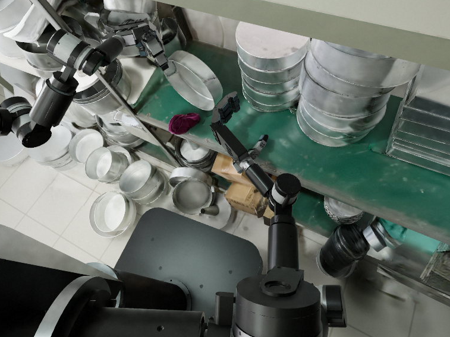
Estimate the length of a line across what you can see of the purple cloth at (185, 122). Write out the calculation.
True size ≈ 11.9 cm
Edges: (168, 125), (199, 121)
Size in the image = √((199 - 168)² + (125 - 121)²) = 31 px
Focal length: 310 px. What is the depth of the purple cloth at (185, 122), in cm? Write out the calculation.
Depth = focal length · true size / size in the image = 310 · 11.9 / 31 = 119.0 cm
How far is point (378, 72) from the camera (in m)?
0.75
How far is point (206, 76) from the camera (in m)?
1.02
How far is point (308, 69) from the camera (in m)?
0.89
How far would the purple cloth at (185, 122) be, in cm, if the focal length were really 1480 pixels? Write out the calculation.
Depth = focal length · true size / size in the image = 1480 · 11.9 / 31 = 568.1 cm
